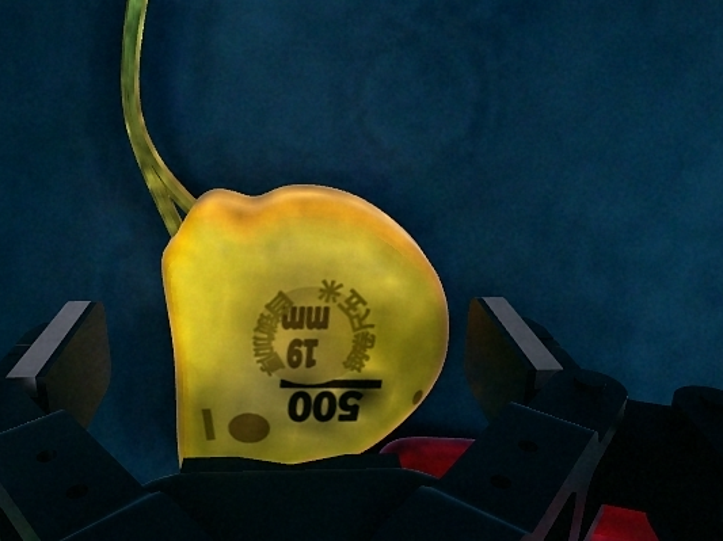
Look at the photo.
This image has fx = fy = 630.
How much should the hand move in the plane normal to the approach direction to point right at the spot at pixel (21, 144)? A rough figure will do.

7cm left, 4cm up.

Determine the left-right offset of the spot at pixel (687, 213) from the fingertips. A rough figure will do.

11cm right.

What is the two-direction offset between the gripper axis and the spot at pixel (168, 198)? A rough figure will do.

3cm left, 3cm up.

